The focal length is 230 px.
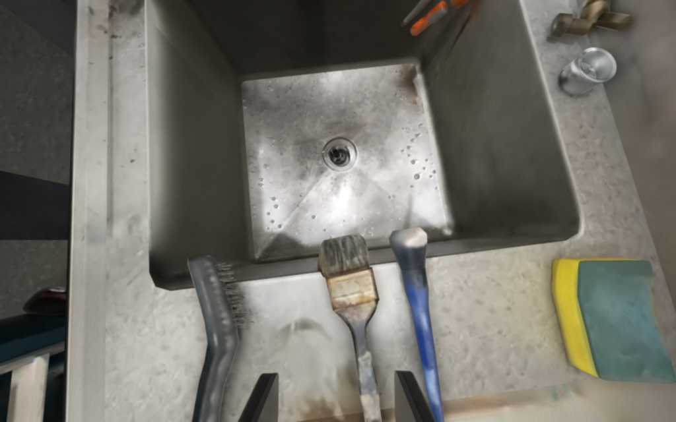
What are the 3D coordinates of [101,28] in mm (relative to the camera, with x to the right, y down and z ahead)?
(-303, -234, 291)

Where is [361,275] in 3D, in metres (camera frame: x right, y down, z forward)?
(0.025, 0.068, 0.238)

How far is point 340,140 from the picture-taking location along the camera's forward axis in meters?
0.58

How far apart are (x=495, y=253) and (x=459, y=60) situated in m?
0.38

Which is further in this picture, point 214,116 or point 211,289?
point 214,116

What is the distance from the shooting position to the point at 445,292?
25.1 centimetres

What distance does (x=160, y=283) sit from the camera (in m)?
0.26

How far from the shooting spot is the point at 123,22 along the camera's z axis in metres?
0.29

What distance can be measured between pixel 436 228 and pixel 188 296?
498 mm

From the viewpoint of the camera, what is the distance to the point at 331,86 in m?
0.60

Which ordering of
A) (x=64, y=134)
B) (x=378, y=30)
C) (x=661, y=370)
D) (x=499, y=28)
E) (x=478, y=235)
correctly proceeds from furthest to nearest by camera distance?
(x=64, y=134)
(x=378, y=30)
(x=478, y=235)
(x=499, y=28)
(x=661, y=370)

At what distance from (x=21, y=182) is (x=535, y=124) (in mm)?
908

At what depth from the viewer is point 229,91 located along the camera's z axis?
53.3 cm

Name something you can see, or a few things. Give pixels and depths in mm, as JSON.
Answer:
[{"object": "dirty paint brush", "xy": [353, 281], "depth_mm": 238}, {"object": "dark grey wire brush", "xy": [223, 335], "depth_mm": 229}, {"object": "blue brush", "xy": [402, 241], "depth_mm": 228}, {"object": "silver metallic cylinder", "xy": [575, 76], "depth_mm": 265}, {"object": "brass tap", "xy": [592, 9], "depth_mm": 268}]

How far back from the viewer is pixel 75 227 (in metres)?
0.25

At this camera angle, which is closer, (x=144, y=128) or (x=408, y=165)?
(x=144, y=128)

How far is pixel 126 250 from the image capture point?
0.26 m

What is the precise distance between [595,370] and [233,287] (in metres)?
0.37
